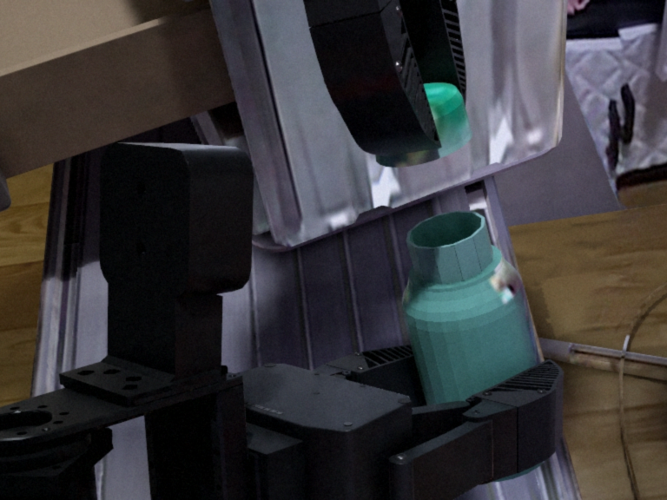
range to the green bottle @ (478, 337):
44.3 cm
sensor-to-cord @ (656, 292) distance:
144.1 cm
depth reading for the spot at pixel (260, 181):
73.8 cm
